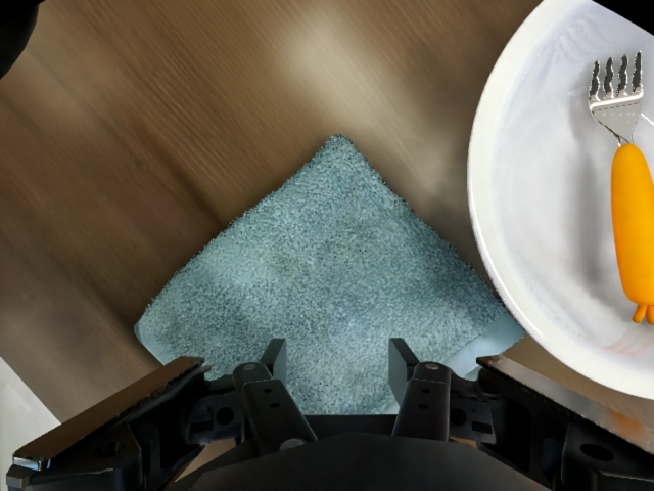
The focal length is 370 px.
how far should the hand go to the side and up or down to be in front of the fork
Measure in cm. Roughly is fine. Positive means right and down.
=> (16, -6)
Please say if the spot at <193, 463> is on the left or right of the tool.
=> left
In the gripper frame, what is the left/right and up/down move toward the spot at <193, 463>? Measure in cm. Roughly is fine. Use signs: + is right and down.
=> (-9, 9)
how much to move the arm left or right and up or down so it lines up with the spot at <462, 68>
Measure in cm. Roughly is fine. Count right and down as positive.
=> (8, -16)
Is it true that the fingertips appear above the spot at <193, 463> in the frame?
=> yes
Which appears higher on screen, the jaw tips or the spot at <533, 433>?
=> the jaw tips
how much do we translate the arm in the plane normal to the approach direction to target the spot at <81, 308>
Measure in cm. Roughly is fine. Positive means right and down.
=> (-16, -1)
